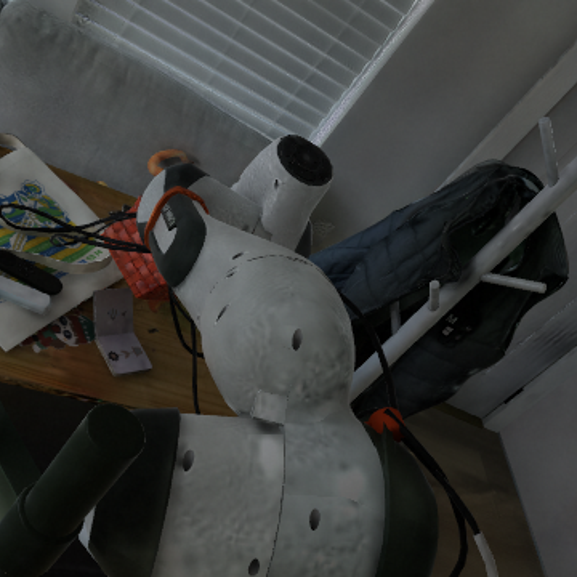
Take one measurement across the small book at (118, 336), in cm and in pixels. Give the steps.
Physical span ≈ 13.6 cm
Endpoints: (106, 288), (129, 375)
Span in pixels = √((129 - 106)² + (375 - 288)²) = 90 px
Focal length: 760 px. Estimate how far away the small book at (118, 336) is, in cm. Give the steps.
Distance from the camera = focal length · physical span / span in pixels = 760 · 13.6 / 90 = 114.8 cm
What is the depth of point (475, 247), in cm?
148.5
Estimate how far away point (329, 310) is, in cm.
49.3
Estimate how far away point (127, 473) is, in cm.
42.3
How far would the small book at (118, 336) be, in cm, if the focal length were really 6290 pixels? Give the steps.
Distance from the camera = focal length · physical span / span in pixels = 6290 · 13.6 / 90 = 950.5 cm
